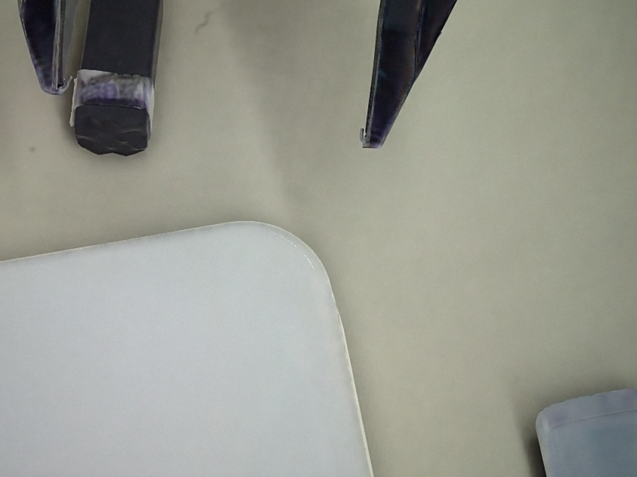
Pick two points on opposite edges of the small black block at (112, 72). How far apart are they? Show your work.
True size ≈ 1.7 cm
Opposite edges: (80, 69), (155, 76)
Apparent size = √((155 − 80)² + (76 − 69)²) = 75 px
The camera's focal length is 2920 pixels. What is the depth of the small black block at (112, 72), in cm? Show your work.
Depth = focal length × true size / apparent size = 2920 × 1.7 / 75 = 66.2 cm
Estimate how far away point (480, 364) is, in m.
0.606
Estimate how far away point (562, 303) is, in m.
0.611
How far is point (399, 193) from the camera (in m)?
0.622
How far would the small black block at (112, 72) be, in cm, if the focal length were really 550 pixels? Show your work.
Depth = focal length × true size / apparent size = 550 × 1.7 / 75 = 12.5 cm
